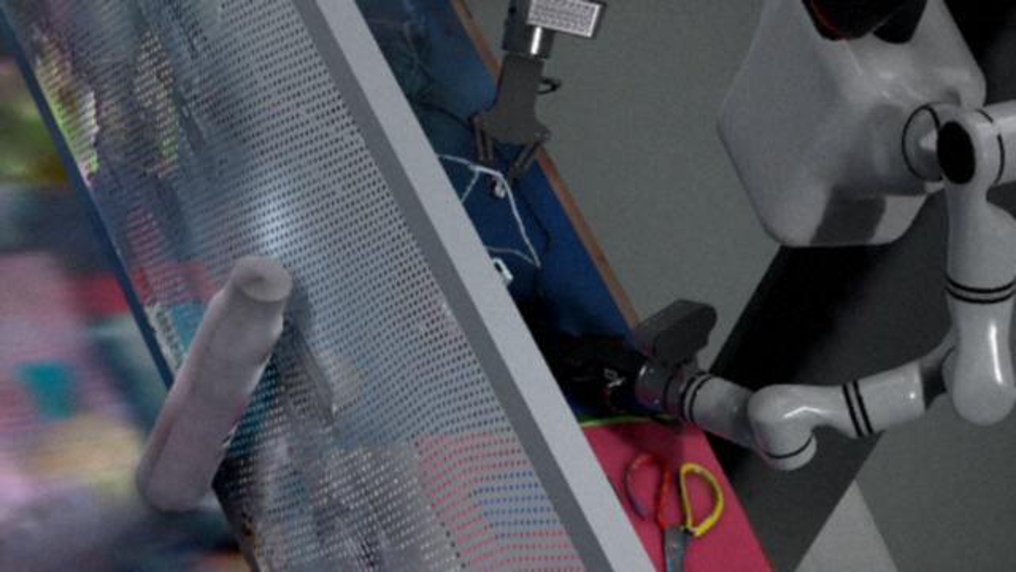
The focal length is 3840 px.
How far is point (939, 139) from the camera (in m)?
3.90
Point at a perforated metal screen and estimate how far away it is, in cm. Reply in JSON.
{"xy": [299, 366], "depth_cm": 382.2}
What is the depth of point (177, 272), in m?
4.18
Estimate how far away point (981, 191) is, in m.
3.88
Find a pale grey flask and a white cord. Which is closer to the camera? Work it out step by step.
Pale grey flask: pixel (229, 345), depth: about 377.7 cm
White cord: pixel (473, 167), depth: about 418.2 cm
Depths: 377.7 < 418.2
Answer: pale grey flask
